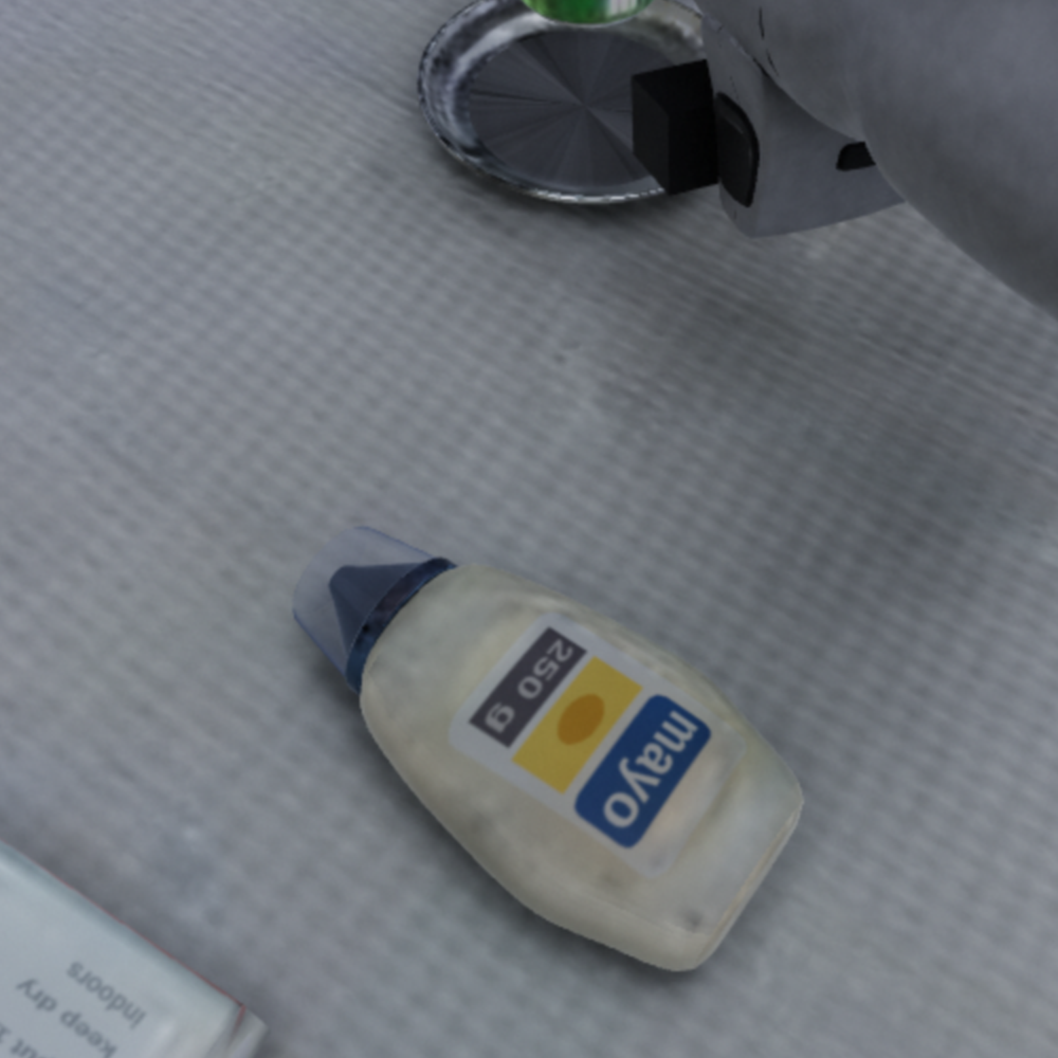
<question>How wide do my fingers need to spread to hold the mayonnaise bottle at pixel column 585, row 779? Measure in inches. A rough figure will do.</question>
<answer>3</answer>
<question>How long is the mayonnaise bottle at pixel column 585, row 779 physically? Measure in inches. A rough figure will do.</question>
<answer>5</answer>
